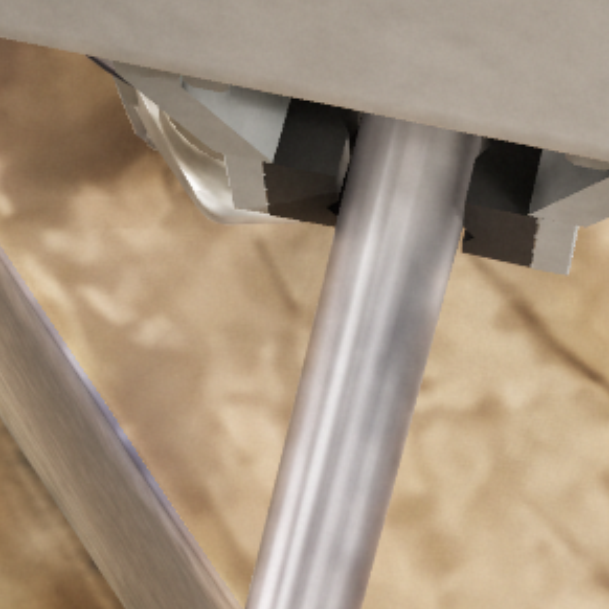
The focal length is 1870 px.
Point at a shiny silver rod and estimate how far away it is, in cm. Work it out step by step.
Pixel: (350, 467)
Edges: (288, 421), (403, 449)
Apparent size = sqrt((403 - 288)^2 + (449 - 421)^2) = 118 px
Real size: about 1.4 cm
Depth = focal length * real size / apparent size = 1870 * 1.4 / 118 = 22.2 cm
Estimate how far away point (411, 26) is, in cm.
18.3
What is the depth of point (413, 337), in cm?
22.6
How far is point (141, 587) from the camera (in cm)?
46.7
